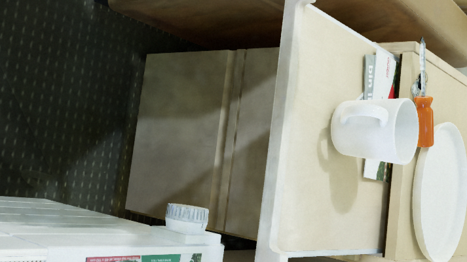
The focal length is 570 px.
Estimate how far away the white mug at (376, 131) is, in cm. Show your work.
True size ≈ 12.8 cm
Edges: (330, 131), (418, 131)
Size in the image = 418 − 330 = 88 px
Depth = focal length × true size ÷ size in the image = 570 × 12.8 ÷ 88 = 82.9 cm
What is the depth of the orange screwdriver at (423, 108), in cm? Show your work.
True size ≈ 18.7 cm
Edges: (420, 38), (425, 147)
Size in the image = √((425 − 420)² + (147 − 38)²) = 109 px
Depth = focal length × true size ÷ size in the image = 570 × 18.7 ÷ 109 = 97.8 cm
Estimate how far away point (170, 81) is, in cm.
133.2
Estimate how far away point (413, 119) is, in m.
0.819
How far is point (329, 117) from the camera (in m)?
0.834
